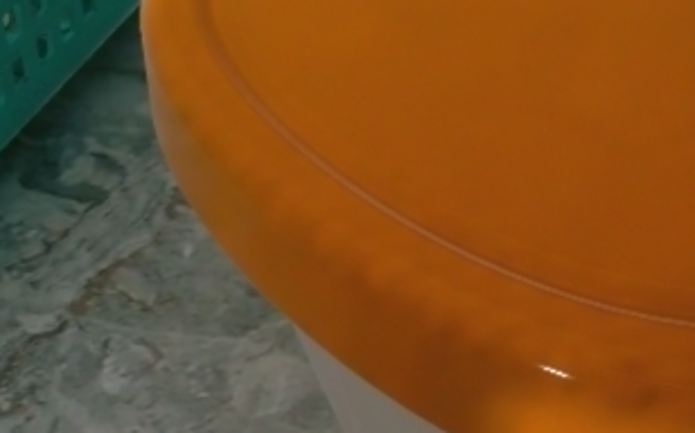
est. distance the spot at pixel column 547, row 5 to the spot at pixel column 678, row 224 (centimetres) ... 2.9
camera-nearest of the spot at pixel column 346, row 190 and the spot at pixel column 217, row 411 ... spot at pixel column 346, row 190
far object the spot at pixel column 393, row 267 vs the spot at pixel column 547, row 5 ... spot at pixel column 547, row 5
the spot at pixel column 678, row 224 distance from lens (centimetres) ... 6.5
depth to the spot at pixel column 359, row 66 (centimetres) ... 8.4
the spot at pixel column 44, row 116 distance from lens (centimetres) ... 27.0
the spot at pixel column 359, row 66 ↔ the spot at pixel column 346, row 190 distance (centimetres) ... 1.6
